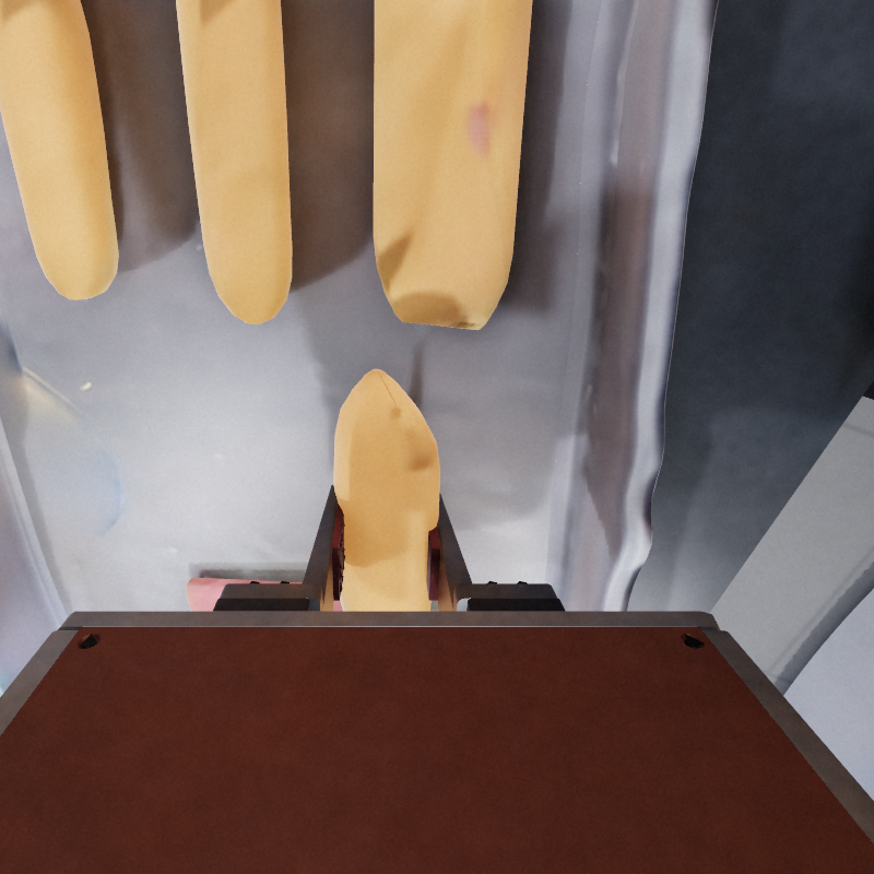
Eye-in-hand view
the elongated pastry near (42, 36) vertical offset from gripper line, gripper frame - 16.4 cm up.
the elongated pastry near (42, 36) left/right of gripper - Left.
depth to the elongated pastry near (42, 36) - 17.9 cm.
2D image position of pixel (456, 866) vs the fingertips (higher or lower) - Lower.
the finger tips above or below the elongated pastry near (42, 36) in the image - Below.
